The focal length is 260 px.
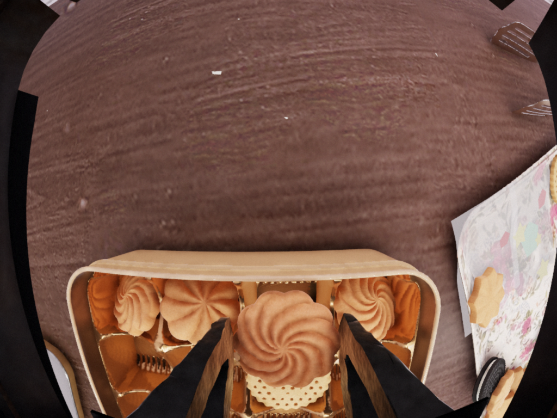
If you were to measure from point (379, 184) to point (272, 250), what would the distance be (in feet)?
0.251

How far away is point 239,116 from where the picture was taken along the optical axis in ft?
0.497

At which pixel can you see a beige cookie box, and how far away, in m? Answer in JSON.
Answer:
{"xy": [154, 266], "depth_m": 0.109}

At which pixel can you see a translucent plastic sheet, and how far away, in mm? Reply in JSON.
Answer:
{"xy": [495, 223], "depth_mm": 136}

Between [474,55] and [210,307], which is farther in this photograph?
[474,55]

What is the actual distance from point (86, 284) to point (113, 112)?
119mm

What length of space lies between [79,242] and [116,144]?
0.079 metres

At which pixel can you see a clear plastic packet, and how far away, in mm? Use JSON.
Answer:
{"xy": [529, 239], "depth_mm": 145}

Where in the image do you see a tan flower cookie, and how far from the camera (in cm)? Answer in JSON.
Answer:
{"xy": [488, 284], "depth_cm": 13.3}

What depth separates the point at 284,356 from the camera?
8.7 centimetres

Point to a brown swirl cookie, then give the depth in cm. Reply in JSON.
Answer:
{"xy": [279, 323], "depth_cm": 9.0}

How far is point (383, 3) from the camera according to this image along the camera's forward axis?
0.489ft

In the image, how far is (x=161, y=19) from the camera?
0.151 m

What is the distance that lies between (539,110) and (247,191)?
0.803ft

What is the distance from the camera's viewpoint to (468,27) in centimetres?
14.8

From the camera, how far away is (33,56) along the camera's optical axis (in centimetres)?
15.3

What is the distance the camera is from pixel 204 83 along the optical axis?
15.1 centimetres

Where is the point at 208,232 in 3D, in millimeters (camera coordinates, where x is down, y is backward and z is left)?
(14, -153, 42)

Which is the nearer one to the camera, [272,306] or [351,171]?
[272,306]

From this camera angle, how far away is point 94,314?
0.377 feet

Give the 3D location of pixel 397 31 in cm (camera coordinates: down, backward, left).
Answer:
(-13.3, -14.9, -8.9)
